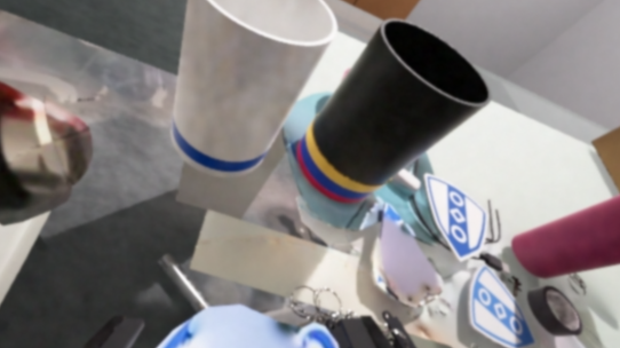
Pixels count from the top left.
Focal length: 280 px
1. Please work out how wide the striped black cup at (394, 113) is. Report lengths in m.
0.097 metres
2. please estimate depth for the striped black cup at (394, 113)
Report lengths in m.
0.214 metres
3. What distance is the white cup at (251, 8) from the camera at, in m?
0.241 metres
